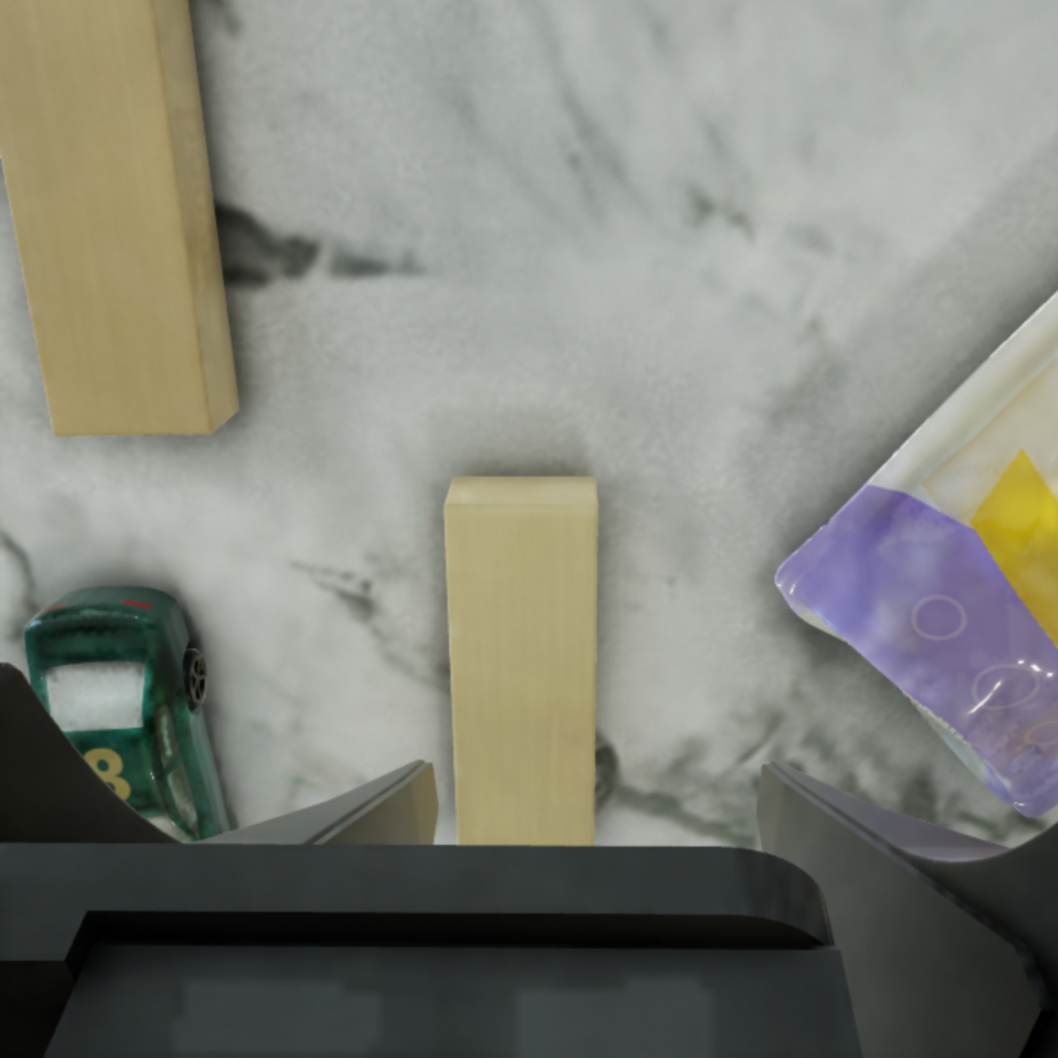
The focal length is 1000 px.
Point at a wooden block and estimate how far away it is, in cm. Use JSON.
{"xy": [547, 599], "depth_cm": 16.8}
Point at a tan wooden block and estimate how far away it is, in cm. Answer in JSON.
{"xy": [102, 350], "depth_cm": 15.3}
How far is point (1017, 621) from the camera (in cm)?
15.4
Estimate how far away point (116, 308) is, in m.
0.151
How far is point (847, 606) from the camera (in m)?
0.163
